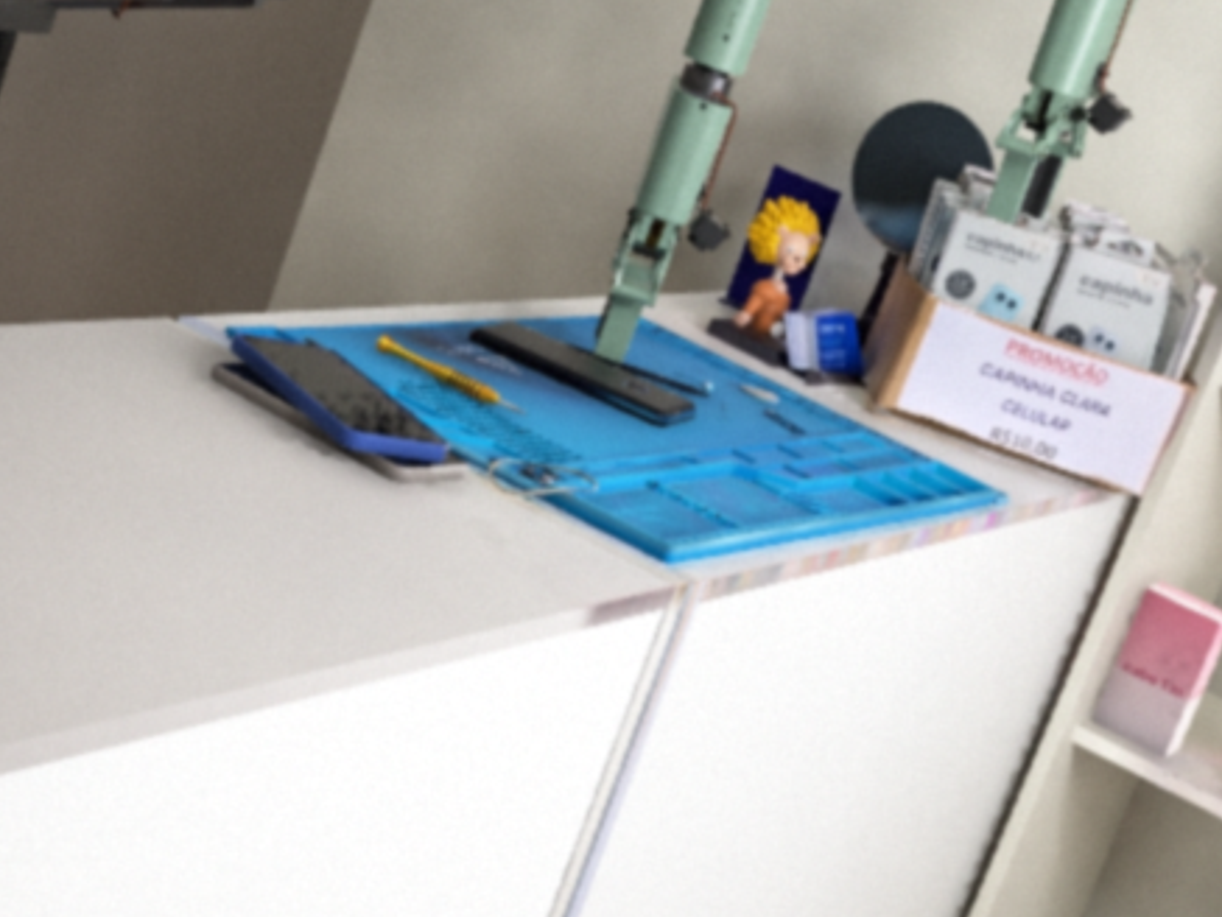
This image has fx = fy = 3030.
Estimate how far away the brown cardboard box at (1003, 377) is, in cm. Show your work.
Physical size ≈ 26.3 cm
Edges: (872, 323), (1168, 446)
Apparent size = √((1168 − 872)² + (446 − 323)²) = 321 px
Depth = focal length × physical size ÷ apparent size = 3030 × 26.3 ÷ 321 = 248.3 cm
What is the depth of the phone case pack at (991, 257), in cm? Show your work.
Physical size ≈ 8.5 cm
Edges: (945, 240), (1045, 277)
Apparent size = √((1045 − 945)² + (277 − 240)²) = 107 px
Depth = focal length × physical size ÷ apparent size = 3030 × 8.5 ÷ 107 = 240.7 cm
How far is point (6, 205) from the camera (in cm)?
354.1
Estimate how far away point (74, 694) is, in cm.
132.5
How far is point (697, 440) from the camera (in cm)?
214.4
